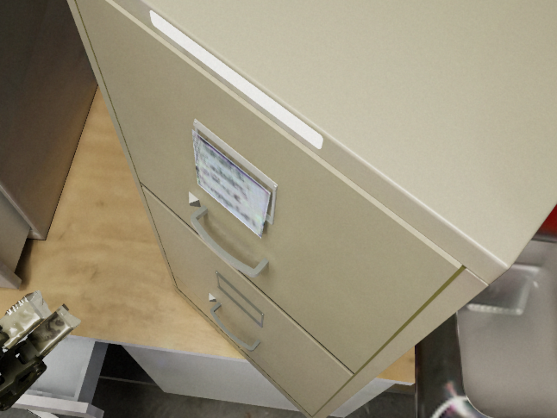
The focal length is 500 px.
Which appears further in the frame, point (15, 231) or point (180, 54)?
point (15, 231)

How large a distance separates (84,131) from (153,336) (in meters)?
0.54

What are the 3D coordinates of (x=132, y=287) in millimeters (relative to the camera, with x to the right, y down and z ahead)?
(-300, 161, 1026)

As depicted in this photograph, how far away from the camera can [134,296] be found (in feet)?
3.34

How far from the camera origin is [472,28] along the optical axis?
1.062ft

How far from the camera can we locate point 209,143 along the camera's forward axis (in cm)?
39.8

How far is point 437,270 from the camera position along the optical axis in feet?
0.95

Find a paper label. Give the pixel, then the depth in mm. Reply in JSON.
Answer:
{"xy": [236, 198], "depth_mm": 417}

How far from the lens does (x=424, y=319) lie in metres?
0.34

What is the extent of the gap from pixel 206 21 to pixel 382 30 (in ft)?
0.36

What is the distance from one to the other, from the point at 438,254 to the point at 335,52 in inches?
5.34

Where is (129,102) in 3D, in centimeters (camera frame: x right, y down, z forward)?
(-13.9, -9.9, 46.7)

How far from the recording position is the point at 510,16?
33.1 centimetres

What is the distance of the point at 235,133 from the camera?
0.35 metres

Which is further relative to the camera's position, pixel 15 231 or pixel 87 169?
pixel 87 169

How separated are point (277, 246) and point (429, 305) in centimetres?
16.0

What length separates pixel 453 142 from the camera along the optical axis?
0.28m

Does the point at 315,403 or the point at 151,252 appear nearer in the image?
the point at 315,403
